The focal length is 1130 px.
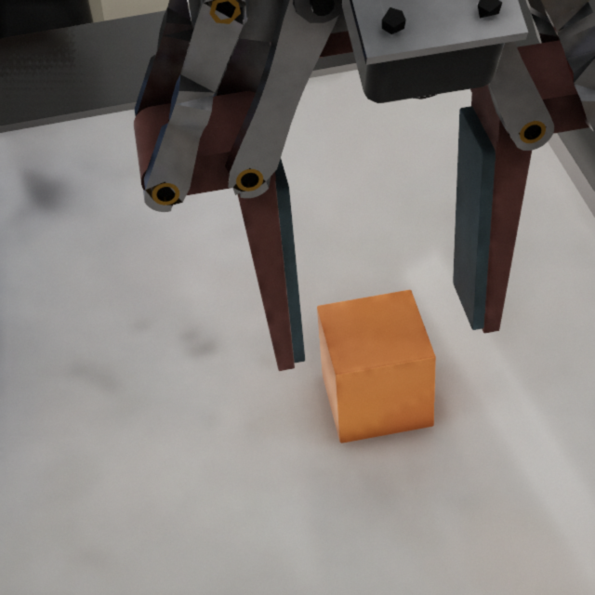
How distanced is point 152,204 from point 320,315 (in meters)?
0.085

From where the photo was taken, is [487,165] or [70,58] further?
[70,58]

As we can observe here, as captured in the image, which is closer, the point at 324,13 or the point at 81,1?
the point at 324,13

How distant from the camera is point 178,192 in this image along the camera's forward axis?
0.243 meters

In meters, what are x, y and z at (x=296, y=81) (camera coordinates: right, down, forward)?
(0.000, -0.044, 0.229)

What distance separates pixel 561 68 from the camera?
25.8 cm

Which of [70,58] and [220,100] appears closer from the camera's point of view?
[220,100]

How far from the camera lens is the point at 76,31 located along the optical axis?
494 mm

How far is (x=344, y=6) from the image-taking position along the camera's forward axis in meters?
0.204

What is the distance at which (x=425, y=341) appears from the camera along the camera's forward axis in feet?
1.005

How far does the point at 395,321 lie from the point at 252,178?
8.3 centimetres

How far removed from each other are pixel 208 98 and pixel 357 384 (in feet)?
0.340

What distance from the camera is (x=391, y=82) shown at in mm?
193

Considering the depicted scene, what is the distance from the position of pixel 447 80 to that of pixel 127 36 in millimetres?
317

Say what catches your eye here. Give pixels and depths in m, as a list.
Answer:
- orange cube [369, 399]: 0.309 m

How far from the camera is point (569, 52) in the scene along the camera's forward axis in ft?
0.787

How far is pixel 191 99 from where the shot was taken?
229 millimetres

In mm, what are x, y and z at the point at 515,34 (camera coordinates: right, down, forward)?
(36, -43, 184)
